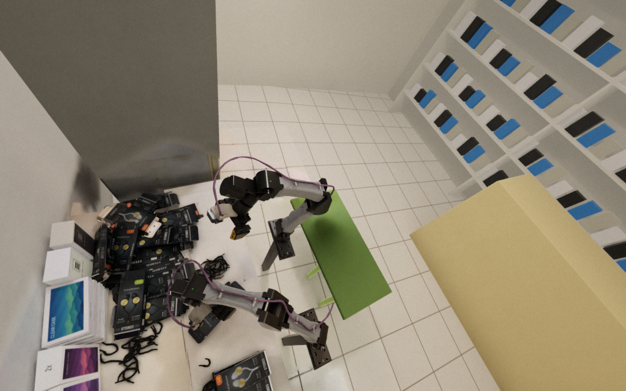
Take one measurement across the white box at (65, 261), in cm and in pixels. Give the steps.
True span ≈ 10.4 cm
Opposite edges: (63, 248), (69, 281)
Span in the image = √((69 - 63)² + (281 - 248)²) = 34 px
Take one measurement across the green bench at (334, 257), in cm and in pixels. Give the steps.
True span ≈ 40.4 cm
Opposite edges: (311, 270), (364, 241)
Span in the image = √((364 - 311)² + (270 - 241)²) = 60 px
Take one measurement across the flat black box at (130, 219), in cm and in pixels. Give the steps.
True span ≈ 23.0 cm
Opposite edges: (101, 210), (158, 228)
Span in the image = √((158 - 101)² + (228 - 210)²) = 60 px
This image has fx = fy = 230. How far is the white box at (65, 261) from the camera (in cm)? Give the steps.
Depth = focal length · true span / span in the image = 230 · 10.4 / 34 = 70.4 cm
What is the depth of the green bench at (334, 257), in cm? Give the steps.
Depth = focal length · true span / span in the image = 230 · 40.4 / 60 = 154.9 cm
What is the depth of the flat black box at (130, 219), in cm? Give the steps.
Depth = focal length · true span / span in the image = 230 · 23.0 / 60 = 88.2 cm
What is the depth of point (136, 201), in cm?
98.0
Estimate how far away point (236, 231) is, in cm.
75.4
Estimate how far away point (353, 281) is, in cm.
133.7
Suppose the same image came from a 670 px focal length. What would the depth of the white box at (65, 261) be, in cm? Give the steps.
Depth = focal length · true span / span in the image = 670 · 10.4 / 34 = 204.9 cm
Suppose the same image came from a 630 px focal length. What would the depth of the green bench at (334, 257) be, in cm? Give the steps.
Depth = focal length · true span / span in the image = 630 · 40.4 / 60 = 424.2 cm
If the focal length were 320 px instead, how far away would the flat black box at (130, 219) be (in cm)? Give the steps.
Depth = focal length · true span / span in the image = 320 · 23.0 / 60 = 122.7 cm
